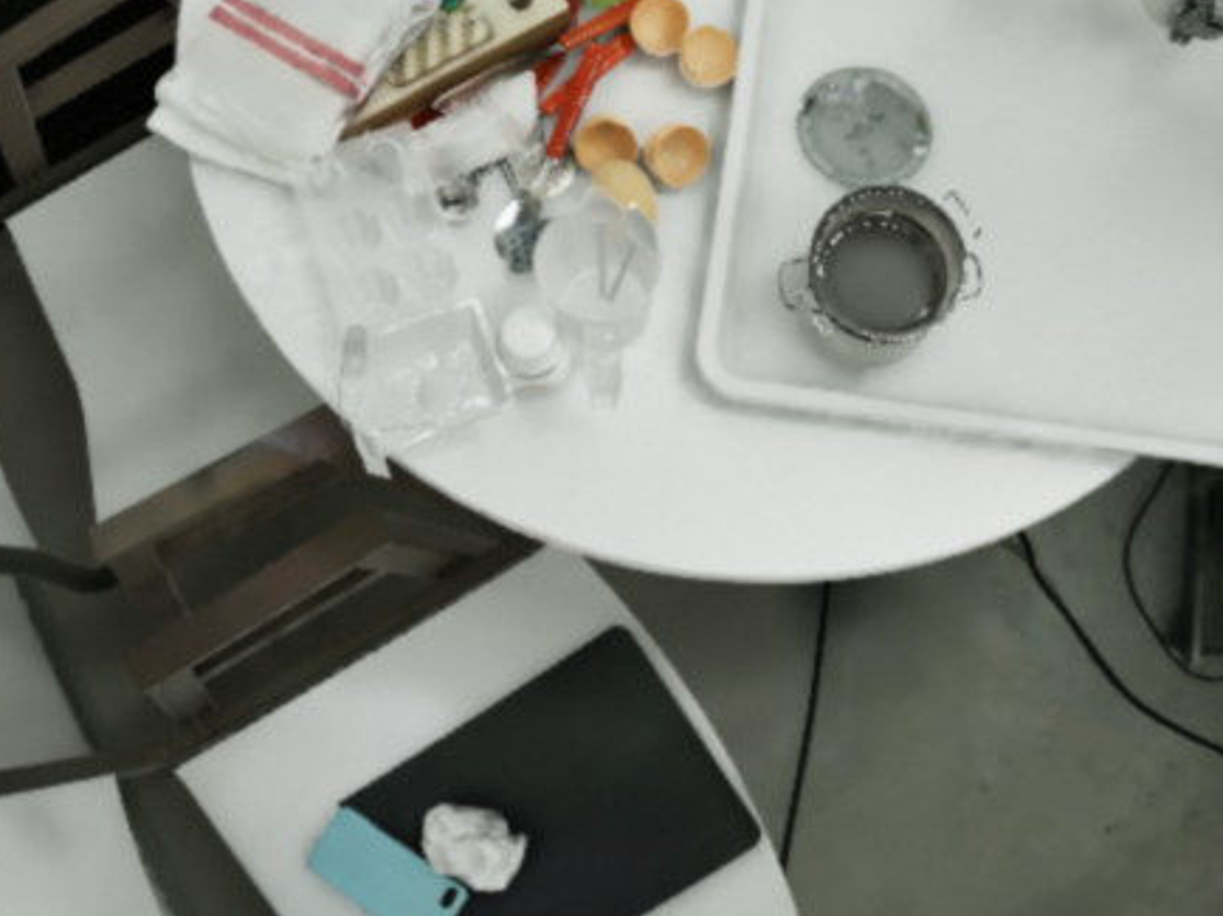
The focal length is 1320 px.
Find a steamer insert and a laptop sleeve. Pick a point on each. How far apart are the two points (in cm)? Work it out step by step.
Steamer insert: at (863, 260), depth ≈ 83.9 cm
Laptop sleeve: at (663, 824), depth ≈ 106.8 cm
Difference in the image plane ≈ 48.2 cm
Depth difference = 106.8 − 83.9 = 22.9 cm
Total distance = √(difference in the image plane² + depth difference²) = √(48.2² + 22.9²) = 53.4 cm
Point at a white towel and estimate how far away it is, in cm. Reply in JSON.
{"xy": [274, 60], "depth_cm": 91.2}
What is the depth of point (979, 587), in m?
1.521
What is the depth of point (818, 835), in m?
1.440
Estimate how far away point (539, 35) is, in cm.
93.5
